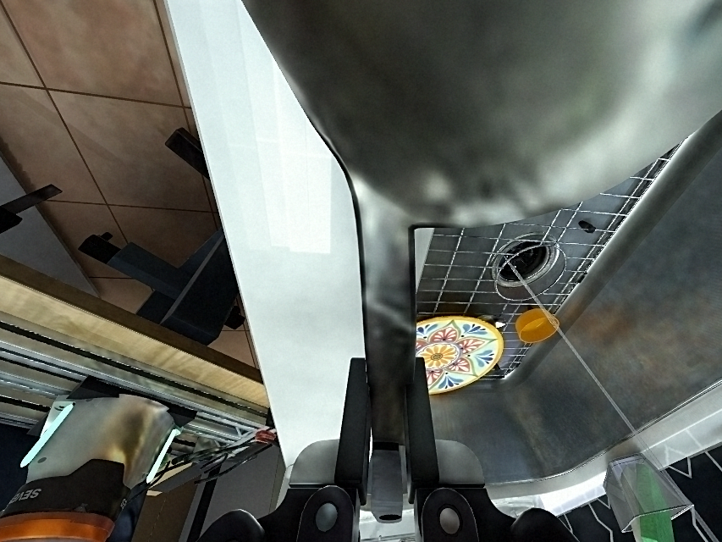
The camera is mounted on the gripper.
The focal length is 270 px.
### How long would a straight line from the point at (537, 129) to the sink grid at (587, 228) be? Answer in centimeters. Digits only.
45.8

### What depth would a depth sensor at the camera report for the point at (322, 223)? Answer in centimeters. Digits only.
11.6

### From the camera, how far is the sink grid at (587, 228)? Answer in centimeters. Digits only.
37.3

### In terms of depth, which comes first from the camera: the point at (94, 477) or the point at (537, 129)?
point at (537, 129)

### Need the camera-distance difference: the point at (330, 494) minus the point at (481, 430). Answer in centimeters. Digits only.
-49.8

